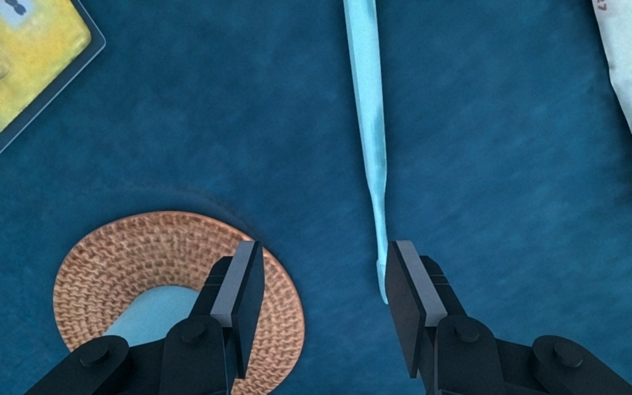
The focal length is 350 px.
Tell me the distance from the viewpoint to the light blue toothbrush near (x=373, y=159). Approximately 0.175 metres
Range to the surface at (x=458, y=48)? Approximately 0.169 metres
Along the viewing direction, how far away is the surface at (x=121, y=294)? Approximately 0.215 metres
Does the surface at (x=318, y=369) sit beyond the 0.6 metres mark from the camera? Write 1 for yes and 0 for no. 0
